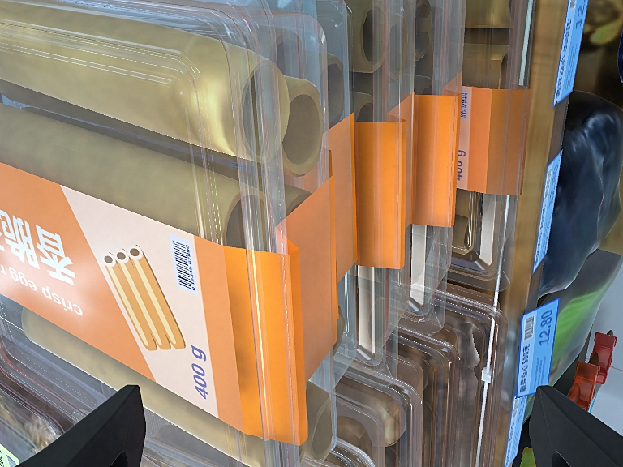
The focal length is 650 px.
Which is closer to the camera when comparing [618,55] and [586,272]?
[618,55]

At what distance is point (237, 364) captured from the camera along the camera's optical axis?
0.657ft

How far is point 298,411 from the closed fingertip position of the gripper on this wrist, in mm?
55

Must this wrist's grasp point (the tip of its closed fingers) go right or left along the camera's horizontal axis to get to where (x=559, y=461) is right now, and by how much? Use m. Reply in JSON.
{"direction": "right", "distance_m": 0.046}

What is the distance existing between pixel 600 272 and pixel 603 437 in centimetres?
93.1

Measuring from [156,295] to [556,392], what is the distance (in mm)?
127

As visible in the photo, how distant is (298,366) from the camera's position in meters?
0.19

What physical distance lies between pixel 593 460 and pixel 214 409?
13.4cm

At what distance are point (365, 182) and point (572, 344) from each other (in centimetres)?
92.9

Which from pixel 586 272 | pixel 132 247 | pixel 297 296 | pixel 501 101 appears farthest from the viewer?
pixel 586 272

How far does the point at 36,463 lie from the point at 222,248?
82 millimetres

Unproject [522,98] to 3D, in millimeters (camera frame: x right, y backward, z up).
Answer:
(116, -356, 74)

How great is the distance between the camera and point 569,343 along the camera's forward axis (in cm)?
108.0

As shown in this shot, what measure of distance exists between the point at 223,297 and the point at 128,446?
5.9cm

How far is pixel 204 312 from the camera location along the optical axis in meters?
0.20

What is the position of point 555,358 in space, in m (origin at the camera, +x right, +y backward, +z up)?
(0.394, -1.044, -0.203)

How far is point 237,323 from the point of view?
192mm

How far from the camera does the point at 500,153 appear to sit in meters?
0.37

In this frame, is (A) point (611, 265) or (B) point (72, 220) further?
(A) point (611, 265)

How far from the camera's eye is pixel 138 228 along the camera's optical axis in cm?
20.3

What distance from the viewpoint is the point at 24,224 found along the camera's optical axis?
25.1cm

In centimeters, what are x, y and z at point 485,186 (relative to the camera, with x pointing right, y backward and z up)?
(10.4, -38.5, 2.8)

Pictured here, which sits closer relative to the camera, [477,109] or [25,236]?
[25,236]

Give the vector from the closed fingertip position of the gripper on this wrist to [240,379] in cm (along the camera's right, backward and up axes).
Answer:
(-2.8, -5.4, -0.6)

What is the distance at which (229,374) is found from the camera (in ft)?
0.67

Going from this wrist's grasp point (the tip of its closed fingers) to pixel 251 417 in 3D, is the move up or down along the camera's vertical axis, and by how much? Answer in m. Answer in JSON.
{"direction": "down", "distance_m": 0.020}

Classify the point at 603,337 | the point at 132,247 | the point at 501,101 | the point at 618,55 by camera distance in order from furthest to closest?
the point at 603,337
the point at 618,55
the point at 501,101
the point at 132,247
